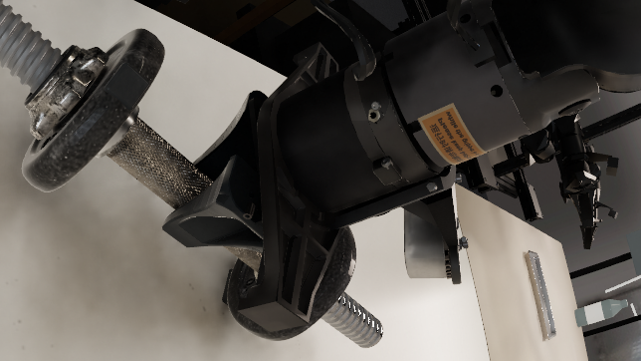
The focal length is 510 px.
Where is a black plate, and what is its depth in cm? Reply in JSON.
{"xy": [107, 87], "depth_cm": 19.4}
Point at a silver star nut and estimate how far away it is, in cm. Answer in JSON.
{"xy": [78, 63], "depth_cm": 21.4}
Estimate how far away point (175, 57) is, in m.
0.377
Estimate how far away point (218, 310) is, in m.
0.318
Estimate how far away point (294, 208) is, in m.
0.209
